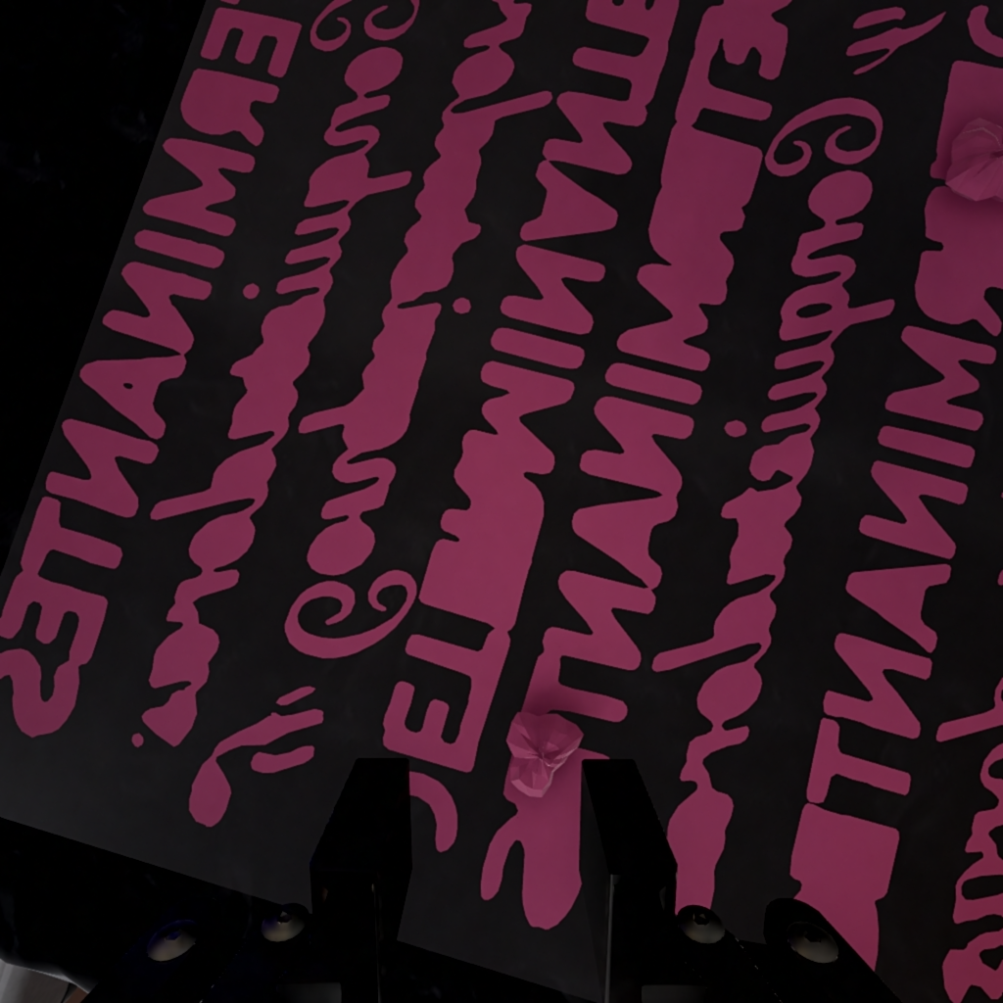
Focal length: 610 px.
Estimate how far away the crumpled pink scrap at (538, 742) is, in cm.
11.9
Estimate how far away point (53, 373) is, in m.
0.14
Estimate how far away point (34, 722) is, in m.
0.13
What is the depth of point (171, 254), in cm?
14.0
